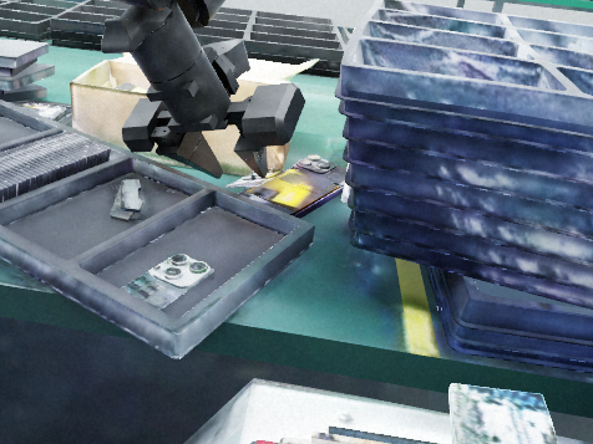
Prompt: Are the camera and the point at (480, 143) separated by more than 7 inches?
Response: yes

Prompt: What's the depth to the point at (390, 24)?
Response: roughly 22.6 inches

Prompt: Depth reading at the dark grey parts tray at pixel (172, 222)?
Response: roughly 21.2 inches

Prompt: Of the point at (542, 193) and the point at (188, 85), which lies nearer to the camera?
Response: the point at (542, 193)

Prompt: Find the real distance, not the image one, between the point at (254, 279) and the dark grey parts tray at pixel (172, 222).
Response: roughly 4.4 inches

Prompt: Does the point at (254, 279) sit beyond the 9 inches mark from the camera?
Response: yes

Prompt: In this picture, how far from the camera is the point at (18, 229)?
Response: roughly 19.7 inches

